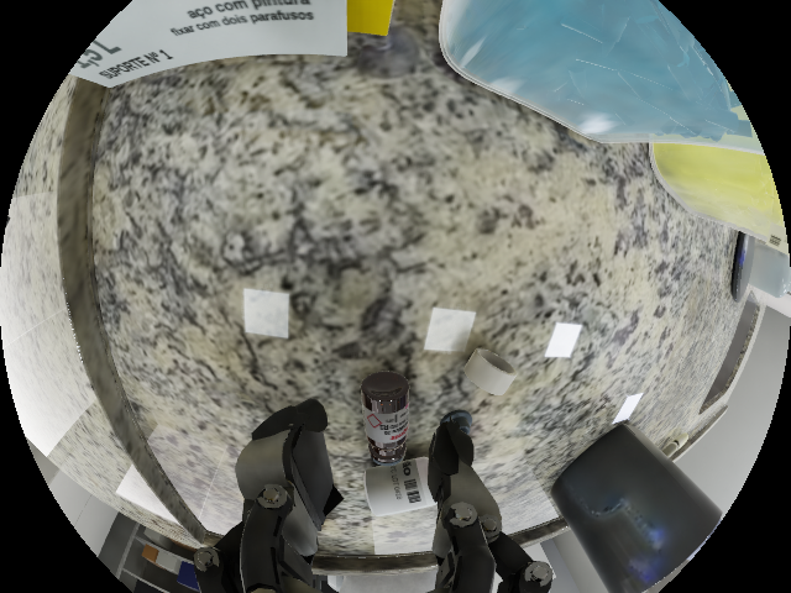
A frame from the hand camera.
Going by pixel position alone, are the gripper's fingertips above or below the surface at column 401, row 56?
The gripper's fingertips appear below the surface at column 401, row 56 in the picture.
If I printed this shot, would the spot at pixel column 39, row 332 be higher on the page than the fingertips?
Yes.
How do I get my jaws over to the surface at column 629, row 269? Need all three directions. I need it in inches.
6.1 inches to the right, 2.8 inches up and 1.5 inches forward in the hand's frame.
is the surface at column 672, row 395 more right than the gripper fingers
Yes.
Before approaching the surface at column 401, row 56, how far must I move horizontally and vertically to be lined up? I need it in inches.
Go 0.3 inches to the right and 6.4 inches up.
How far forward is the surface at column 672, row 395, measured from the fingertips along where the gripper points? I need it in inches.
The surface at column 672, row 395: 2.6 inches.
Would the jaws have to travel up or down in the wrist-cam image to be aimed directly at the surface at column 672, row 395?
The gripper should go down.
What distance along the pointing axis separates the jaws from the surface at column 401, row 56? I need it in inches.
Looks like 0.8 inches.
